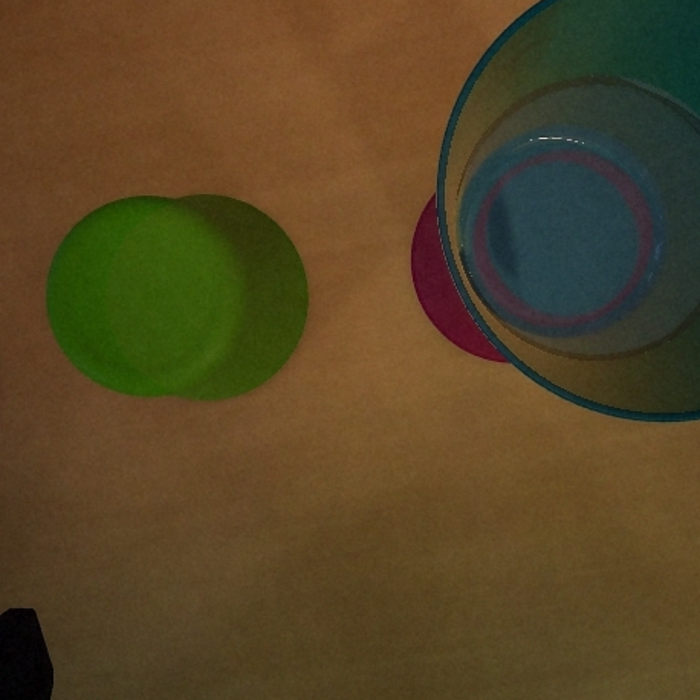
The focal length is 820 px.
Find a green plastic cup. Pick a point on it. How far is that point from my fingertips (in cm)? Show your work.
Where the fingertips would meet: pixel (443, 640), depth: about 10.2 cm
Green plastic cup: pixel (231, 285), depth: about 22.1 cm
Forward = object depth - fingertip depth = 22.1 - 10.2 = 11.9 cm
Right of the fingertips: about -4.5 cm
Down from the fingertips: about -5.0 cm
Total distance = sqrt(forward^2 + right^2 + down^2) = sqrt(11.9^2 + (-4.5)^2 + (-5.0)^2) = 13.7 cm
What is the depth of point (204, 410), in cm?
30.7
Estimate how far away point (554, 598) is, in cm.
30.6
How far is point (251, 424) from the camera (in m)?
0.307
